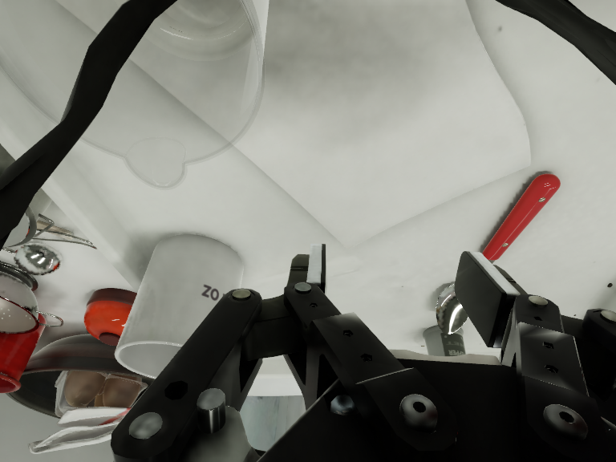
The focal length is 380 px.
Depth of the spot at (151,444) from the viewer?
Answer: I'd estimate 6.6 cm.
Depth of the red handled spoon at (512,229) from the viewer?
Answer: I'd estimate 27.8 cm.
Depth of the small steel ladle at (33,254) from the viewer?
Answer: I'd estimate 33.4 cm.
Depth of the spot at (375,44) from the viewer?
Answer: I'd estimate 18.4 cm.
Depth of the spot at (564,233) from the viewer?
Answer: I'd estimate 29.6 cm.
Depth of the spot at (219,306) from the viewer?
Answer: I'd estimate 10.8 cm.
